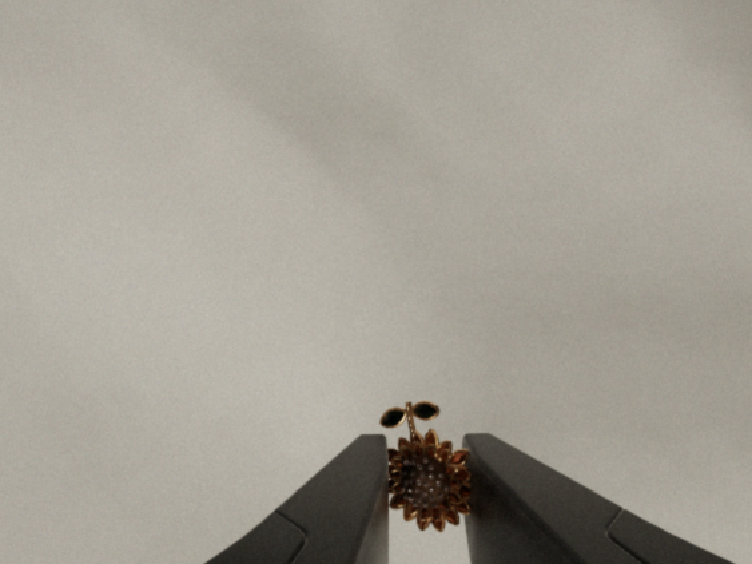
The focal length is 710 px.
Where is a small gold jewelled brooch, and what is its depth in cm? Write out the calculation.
Position in the image: (432, 468)
Endpoints: (420, 401), (434, 527)
Apparent size = √((434 - 420)² + (527 - 401)²) = 127 px
True size ≈ 1.9 cm
Distance from the camera = focal length · true size / apparent size = 710 · 1.9 / 127 = 10.6 cm
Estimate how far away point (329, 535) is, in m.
0.070
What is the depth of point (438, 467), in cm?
10.2
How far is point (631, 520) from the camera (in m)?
0.073
